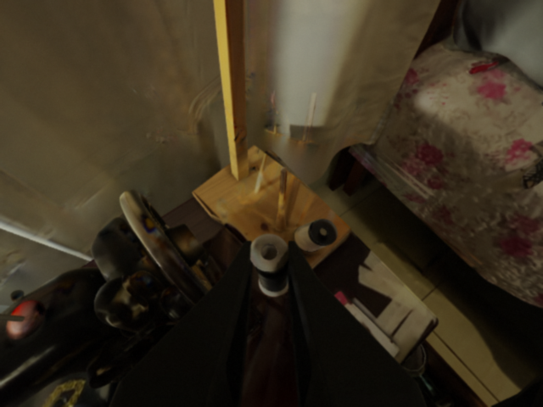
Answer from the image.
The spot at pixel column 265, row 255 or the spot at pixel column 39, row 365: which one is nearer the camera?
The spot at pixel column 265, row 255.
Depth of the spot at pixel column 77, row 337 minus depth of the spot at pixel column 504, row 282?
-0.525 m.
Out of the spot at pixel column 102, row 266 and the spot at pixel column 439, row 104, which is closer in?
The spot at pixel column 102, row 266.
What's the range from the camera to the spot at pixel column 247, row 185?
0.452 m.
